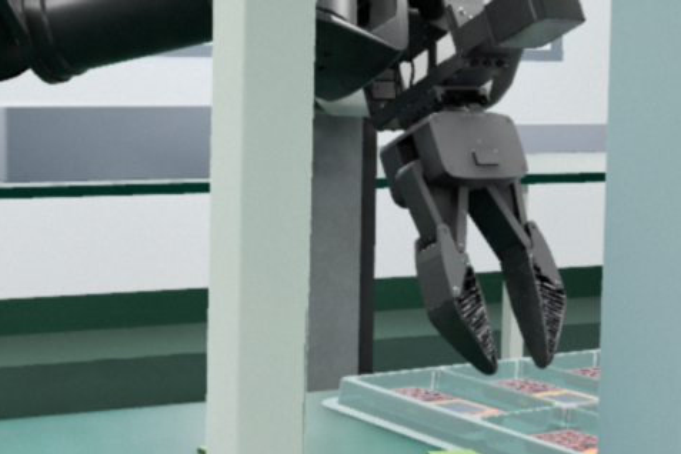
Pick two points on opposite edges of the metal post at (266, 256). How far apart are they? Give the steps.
Real size ≈ 5.7 cm
Endpoints: (208, 256), (309, 257)
Size in the image = √((309 − 208)² + (257 − 256)²) = 101 px
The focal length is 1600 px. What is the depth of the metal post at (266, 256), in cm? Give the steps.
Depth = focal length × real size / size in the image = 1600 × 5.7 / 101 = 90.3 cm
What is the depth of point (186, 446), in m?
1.181
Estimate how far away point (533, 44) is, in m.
1.022
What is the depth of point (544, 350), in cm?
104.5
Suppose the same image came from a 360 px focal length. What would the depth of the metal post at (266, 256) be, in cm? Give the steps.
Depth = focal length × real size / size in the image = 360 × 5.7 / 101 = 20.3 cm
